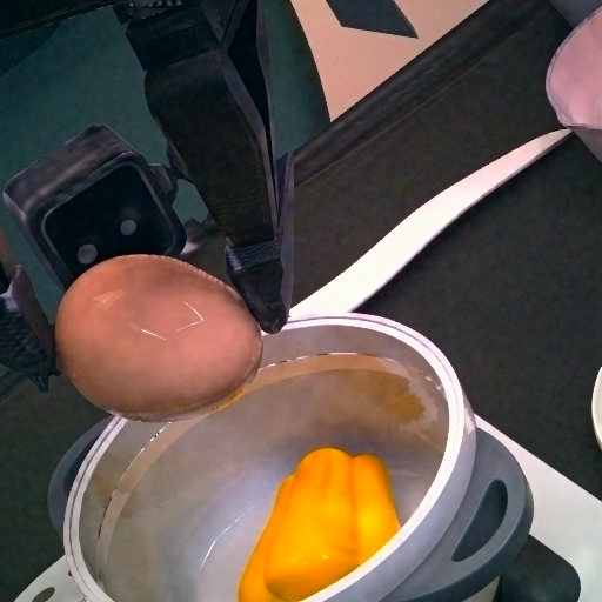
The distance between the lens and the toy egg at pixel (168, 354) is 556 millimetres.
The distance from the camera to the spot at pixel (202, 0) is 511 millimetres.
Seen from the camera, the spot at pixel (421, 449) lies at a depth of 680 millimetres.
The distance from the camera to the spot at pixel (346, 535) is 644 millimetres.
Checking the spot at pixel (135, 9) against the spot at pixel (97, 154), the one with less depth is the spot at pixel (135, 9).
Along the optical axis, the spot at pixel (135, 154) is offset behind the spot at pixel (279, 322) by 261 millimetres.
